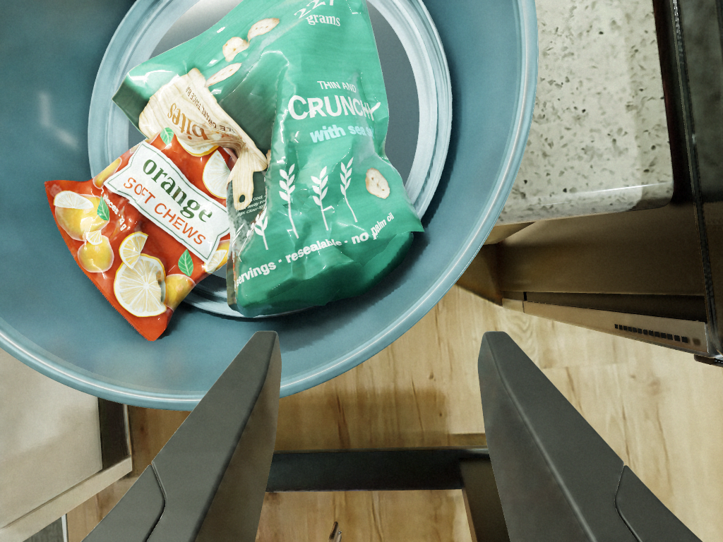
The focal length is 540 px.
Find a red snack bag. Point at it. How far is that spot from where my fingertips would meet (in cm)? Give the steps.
Where the fingertips would meet: pixel (379, 348), depth ≈ 10.8 cm
Red snack bag: pixel (157, 250), depth ≈ 29.5 cm
Forward = object depth - fingertip depth = 29.5 - 10.8 = 18.7 cm
Right of the fingertips ≈ -11.5 cm
Down from the fingertips ≈ -2.7 cm
Straight-line distance = √(forward² + right² + down²) = √(18.7² + (-11.5)² + (-2.7)²) = 22.1 cm
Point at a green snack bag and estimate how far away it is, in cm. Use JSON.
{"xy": [318, 215], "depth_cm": 24.5}
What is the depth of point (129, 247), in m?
0.28
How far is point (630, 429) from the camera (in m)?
1.15
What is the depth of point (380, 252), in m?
0.26
